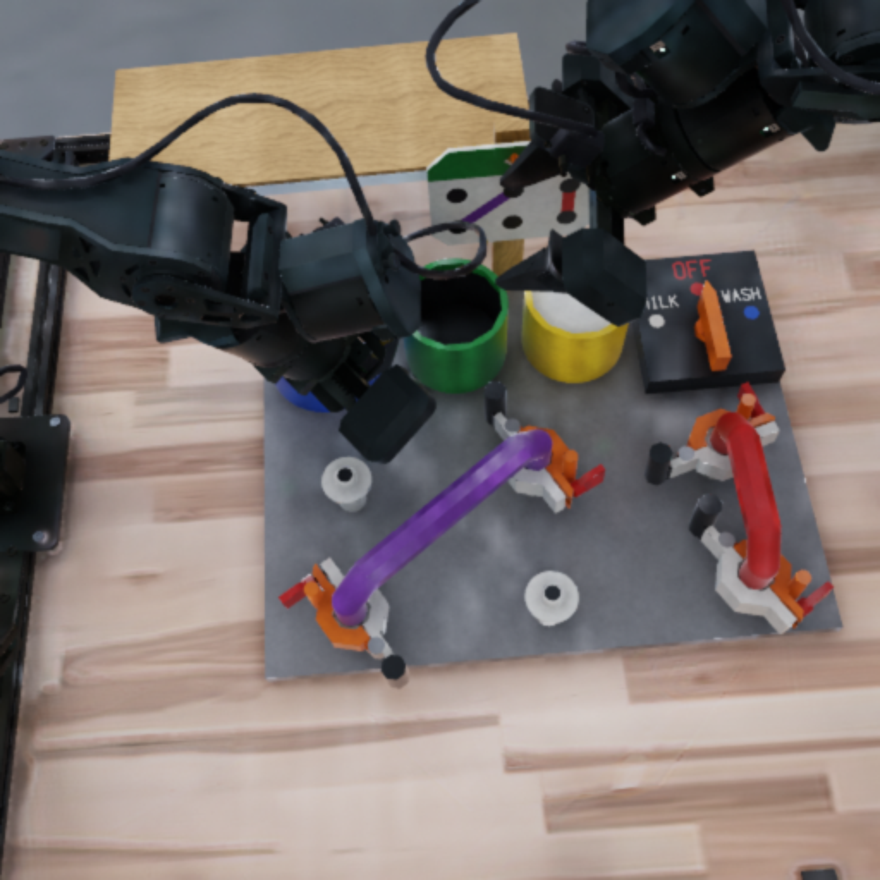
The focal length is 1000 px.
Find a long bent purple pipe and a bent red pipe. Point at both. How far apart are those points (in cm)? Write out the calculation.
Long bent purple pipe: at (351, 600), depth ≈ 70.2 cm
Bent red pipe: at (760, 506), depth ≈ 70.5 cm
Offset across the image ≈ 29.6 cm
Depth offset = 70.5 - 70.2 = 0.3 cm
Straight-line distance = √(offset across the image² + depth offset²) = √(29.6² + 0.3²) = 29.6 cm
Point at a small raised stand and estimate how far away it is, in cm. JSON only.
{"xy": [263, 191], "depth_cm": 81.0}
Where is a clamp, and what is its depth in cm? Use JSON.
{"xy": [781, 611], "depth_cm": 72.2}
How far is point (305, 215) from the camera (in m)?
0.979
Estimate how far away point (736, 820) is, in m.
0.728
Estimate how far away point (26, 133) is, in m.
2.126
